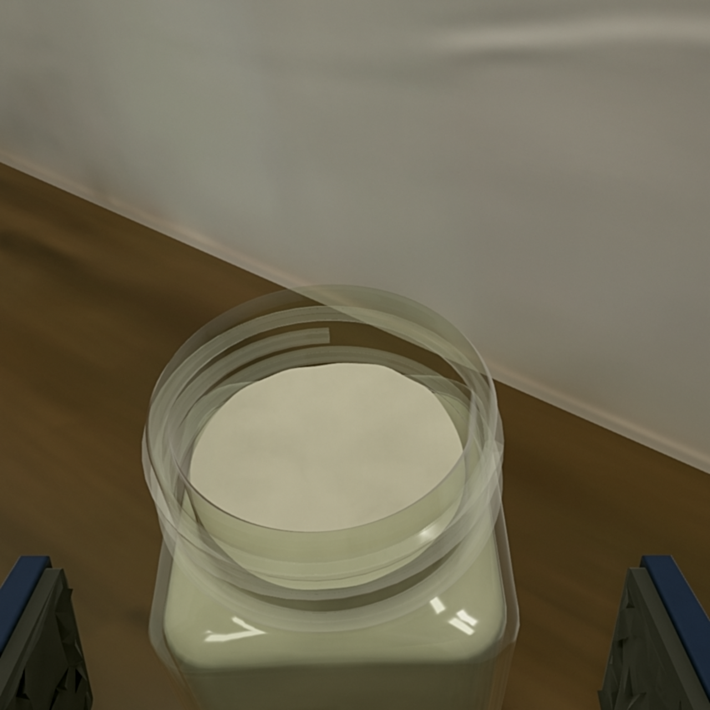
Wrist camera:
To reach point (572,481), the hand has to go right.
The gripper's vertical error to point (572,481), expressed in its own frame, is 33 mm down.
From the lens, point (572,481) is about 190 mm away.
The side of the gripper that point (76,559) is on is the left.
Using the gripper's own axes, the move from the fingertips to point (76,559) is 64 mm to the left, 44 mm down and 64 mm forward.
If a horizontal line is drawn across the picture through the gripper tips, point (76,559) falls above it.
